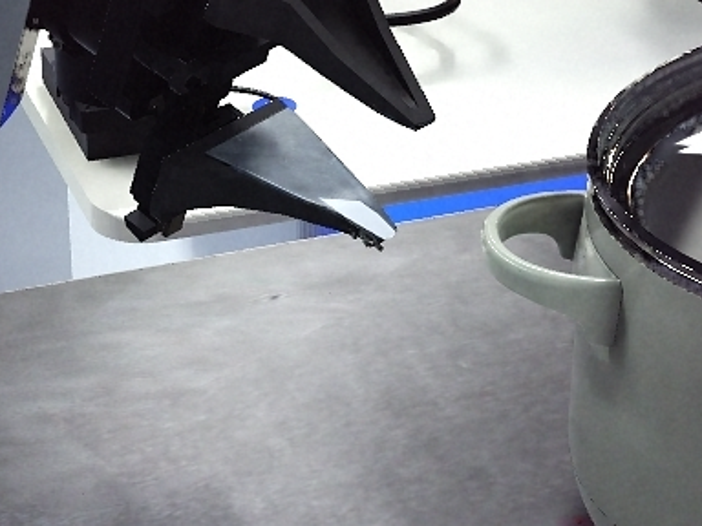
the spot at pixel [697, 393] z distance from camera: 1.09 m
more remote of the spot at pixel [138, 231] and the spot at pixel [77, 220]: The spot at pixel [77, 220]
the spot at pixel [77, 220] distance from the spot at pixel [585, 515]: 0.94 m
